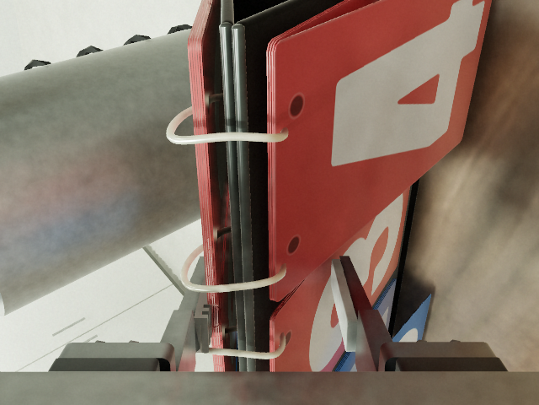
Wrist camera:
| the surface at (54,233) approach depth from the jaw tips (inches) | 5.4 |
| the surface at (80,72) vertical offset from gripper line, tool frame (inches; positive means down) | -2.0 |
| required vertical end effector shift to the surface at (20,104), wrist frame (inches; use signs: + is down) | -1.4 |
